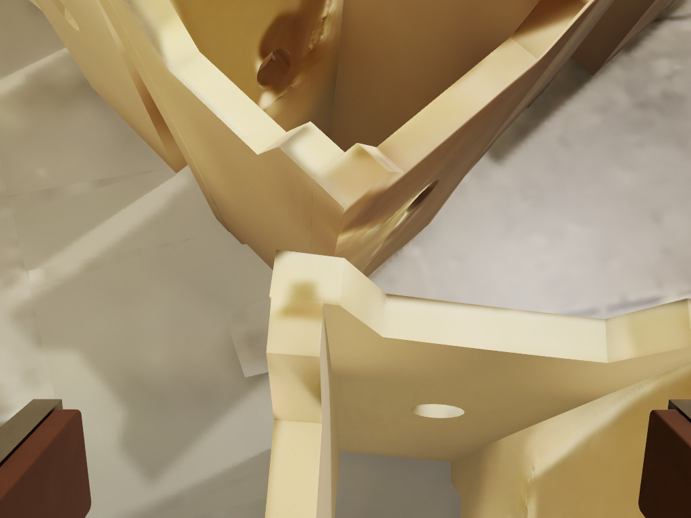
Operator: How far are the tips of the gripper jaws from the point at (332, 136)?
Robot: Close to 22.7 cm.
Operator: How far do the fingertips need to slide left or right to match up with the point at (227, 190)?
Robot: Just about 4.4 cm left.
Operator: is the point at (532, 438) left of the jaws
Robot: no
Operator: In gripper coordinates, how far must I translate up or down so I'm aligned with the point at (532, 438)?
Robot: It's 5.2 cm down in the gripper's frame.
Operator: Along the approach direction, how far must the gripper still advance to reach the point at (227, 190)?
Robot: Still 14.5 cm.
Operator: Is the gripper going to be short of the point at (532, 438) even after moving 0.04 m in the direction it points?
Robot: yes
